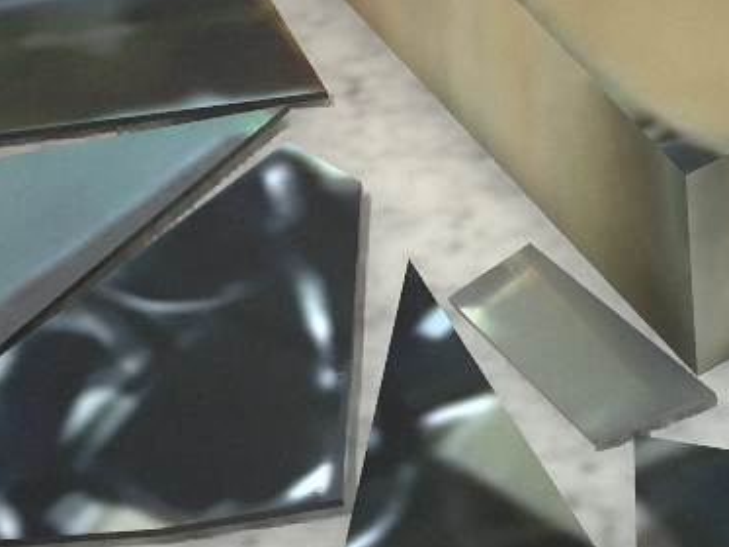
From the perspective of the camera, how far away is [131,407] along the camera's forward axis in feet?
1.108

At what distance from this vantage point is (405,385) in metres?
0.335

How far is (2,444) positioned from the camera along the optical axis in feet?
1.102

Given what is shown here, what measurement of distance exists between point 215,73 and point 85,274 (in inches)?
1.40

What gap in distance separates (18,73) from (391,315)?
0.202ft

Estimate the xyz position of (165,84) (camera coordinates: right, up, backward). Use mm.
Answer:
(-23, 22, -377)

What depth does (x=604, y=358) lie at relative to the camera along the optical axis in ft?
1.100

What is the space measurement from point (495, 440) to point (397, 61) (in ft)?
0.216

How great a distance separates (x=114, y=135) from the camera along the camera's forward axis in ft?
1.228

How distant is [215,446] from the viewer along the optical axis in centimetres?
33.2

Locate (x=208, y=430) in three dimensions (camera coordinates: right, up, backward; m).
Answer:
(-0.016, -0.016, -0.334)

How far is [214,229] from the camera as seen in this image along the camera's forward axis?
0.357 meters

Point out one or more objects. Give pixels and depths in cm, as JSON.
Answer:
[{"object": "dark reflective shard", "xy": [249, 286], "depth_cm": 34.9}, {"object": "brownish flat strip", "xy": [178, 53], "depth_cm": 38.1}, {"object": "brown wooden bar", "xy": [573, 2], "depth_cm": 33.7}]

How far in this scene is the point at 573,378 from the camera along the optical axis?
0.334m
